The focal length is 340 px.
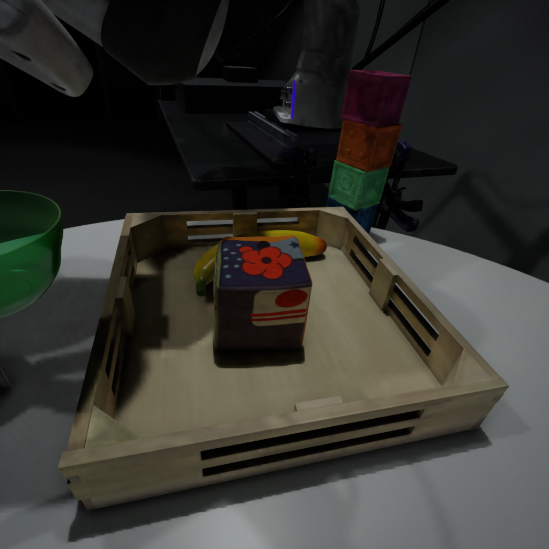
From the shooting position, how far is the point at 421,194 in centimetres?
179.5

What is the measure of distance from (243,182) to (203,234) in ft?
0.748

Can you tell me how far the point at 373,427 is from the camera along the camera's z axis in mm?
226

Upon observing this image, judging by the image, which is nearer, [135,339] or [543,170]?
[135,339]

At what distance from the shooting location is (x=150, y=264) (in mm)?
407

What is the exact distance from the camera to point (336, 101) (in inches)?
29.08

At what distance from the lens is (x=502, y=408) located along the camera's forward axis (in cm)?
28.5

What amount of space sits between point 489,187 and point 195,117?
1.213 m

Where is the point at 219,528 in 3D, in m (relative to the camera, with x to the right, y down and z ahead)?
(-0.032, 0.150, 0.201)

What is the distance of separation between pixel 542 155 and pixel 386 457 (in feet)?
4.705

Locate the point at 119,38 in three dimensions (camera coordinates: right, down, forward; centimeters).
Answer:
(-10.0, -15.2, 22.0)

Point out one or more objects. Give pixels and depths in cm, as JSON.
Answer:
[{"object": "orange block", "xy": [358, 147], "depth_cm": 43.4}, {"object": "green block", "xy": [358, 196], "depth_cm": 45.3}, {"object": "wooden tray", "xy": [134, 387], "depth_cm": 26.9}, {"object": "colourful activity cube", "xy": [262, 286], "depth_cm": 26.6}, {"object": "pink block", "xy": [384, 100], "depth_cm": 39.5}]

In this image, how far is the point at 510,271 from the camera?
0.467 m

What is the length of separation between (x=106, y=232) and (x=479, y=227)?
1.540m

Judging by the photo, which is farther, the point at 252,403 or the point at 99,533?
the point at 252,403

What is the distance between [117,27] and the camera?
0.214 metres

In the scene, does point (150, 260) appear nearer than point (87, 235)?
Yes

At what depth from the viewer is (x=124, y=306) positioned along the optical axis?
28.8cm
